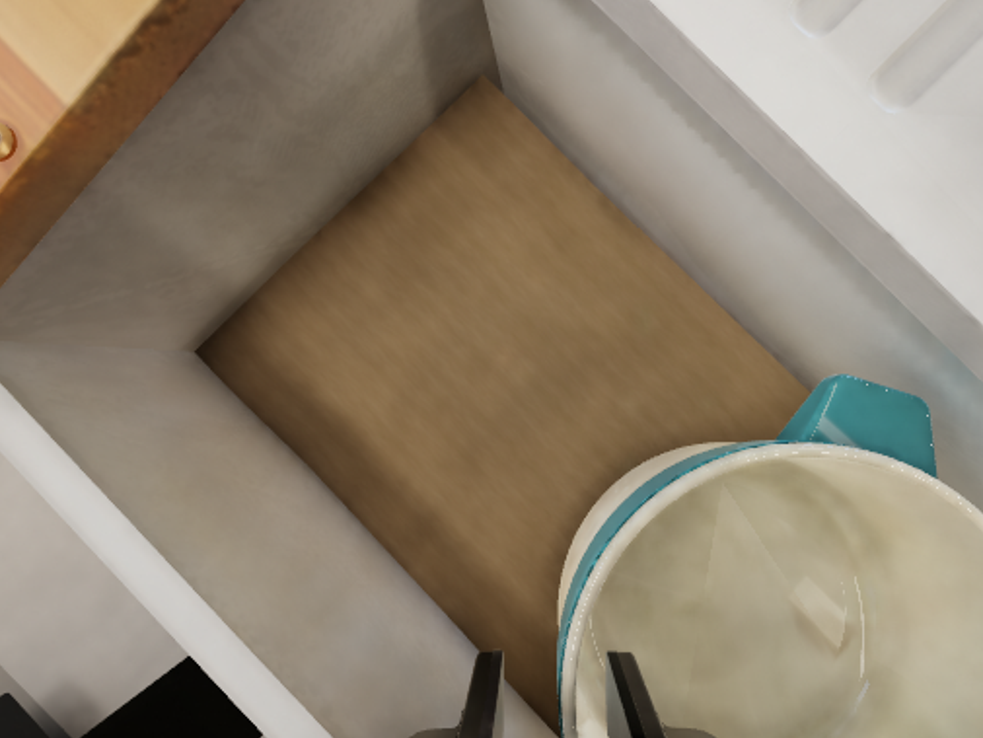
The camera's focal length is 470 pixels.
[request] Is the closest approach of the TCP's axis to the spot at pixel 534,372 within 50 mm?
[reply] Nope.
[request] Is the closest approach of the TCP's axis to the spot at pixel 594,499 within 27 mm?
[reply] Nope.
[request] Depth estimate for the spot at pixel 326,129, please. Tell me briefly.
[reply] Depth: 144 mm.
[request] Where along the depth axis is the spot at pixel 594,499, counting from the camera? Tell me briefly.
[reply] Somewhere near 176 mm.
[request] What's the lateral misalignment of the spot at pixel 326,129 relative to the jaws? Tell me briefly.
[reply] Maybe 69 mm to the left.
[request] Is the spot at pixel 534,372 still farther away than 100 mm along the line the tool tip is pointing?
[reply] Nope.
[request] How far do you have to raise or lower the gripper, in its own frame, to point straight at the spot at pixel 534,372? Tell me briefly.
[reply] Move 89 mm up.
